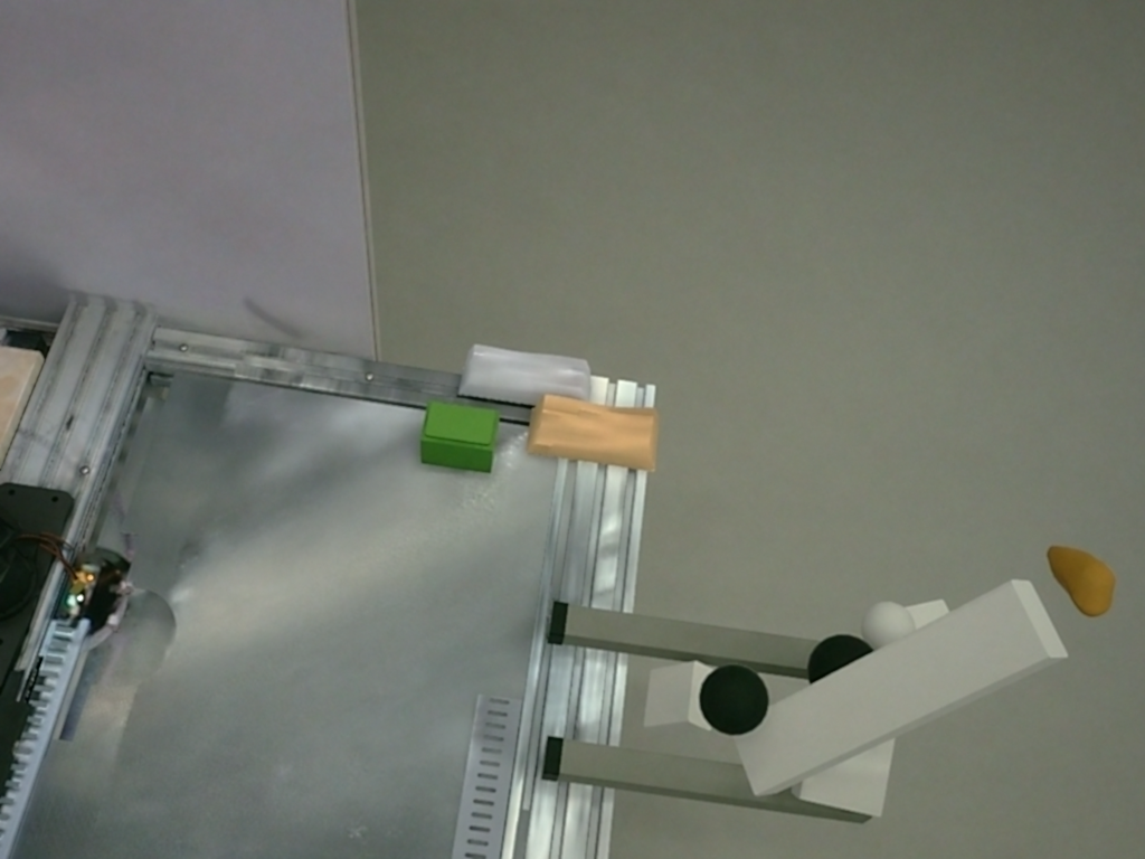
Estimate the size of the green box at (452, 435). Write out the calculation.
True size ≈ 7.2 cm
Edges: (421, 431), (496, 442)
Apparent size = √((496 - 421)² + (442 - 431)²) = 76 px
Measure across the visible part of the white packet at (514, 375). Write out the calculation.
True size ≈ 12.9 cm
Edges: (463, 369), (591, 386)
Apparent size = √((591 - 463)² + (386 - 369)²) = 129 px
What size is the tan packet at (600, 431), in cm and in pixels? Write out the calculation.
True size ≈ 12.7 cm
Edges: (530, 421), (657, 440)
Apparent size = √((657 - 530)² + (440 - 421)²) = 128 px
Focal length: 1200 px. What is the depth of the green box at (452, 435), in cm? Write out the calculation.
Depth = focal length · true size / apparent size = 1200 · 7.2 / 76 = 113.7 cm
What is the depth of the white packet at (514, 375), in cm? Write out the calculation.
Depth = focal length · true size / apparent size = 1200 · 12.9 / 129 = 120.0 cm
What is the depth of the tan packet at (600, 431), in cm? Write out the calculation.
Depth = focal length · true size / apparent size = 1200 · 12.7 / 128 = 119.1 cm
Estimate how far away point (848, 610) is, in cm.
197.0
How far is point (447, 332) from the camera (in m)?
2.167
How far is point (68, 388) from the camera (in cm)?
118.2
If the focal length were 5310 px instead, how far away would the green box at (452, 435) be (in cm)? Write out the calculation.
Depth = focal length · true size / apparent size = 5310 · 7.2 / 76 = 503.1 cm
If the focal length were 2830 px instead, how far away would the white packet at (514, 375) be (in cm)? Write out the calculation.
Depth = focal length · true size / apparent size = 2830 · 12.9 / 129 = 283.0 cm
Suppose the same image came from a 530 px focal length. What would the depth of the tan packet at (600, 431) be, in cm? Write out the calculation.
Depth = focal length · true size / apparent size = 530 · 12.7 / 128 = 52.6 cm
